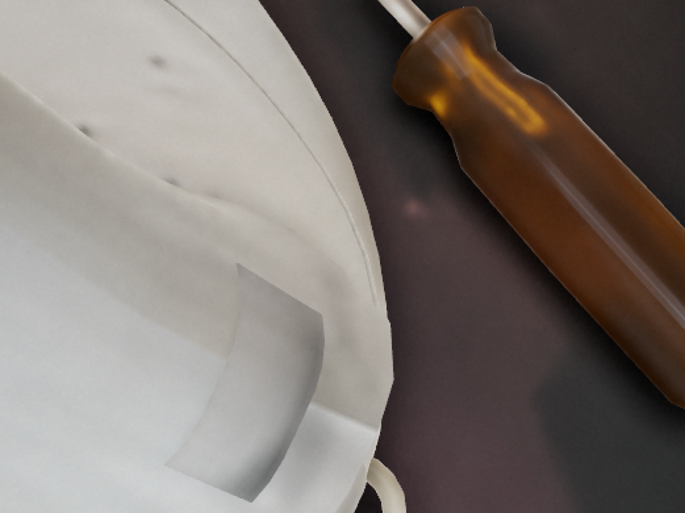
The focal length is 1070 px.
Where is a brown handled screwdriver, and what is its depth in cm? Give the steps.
Location: (677, 322)
Endpoints: (521, 237), (613, 152)
Apparent size = sqrt((613 - 521)^2 + (237 - 152)^2) = 125 px
True size ≈ 2.4 cm
Depth = focal length * true size / apparent size = 1070 * 2.4 / 125 = 20.5 cm
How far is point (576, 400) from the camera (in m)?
0.217
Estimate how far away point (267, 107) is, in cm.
19.5
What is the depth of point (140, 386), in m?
0.147
